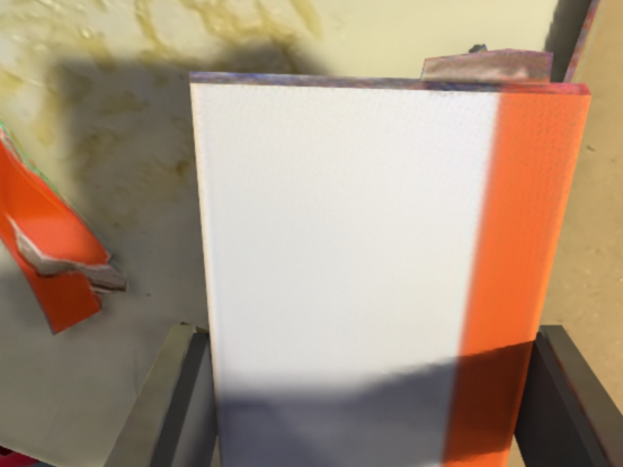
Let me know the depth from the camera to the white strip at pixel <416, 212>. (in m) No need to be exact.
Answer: That's 0.09 meters.
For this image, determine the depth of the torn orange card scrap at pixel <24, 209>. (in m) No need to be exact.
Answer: Its depth is about 0.15 meters.
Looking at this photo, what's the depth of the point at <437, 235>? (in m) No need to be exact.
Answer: Maybe 0.10 meters.
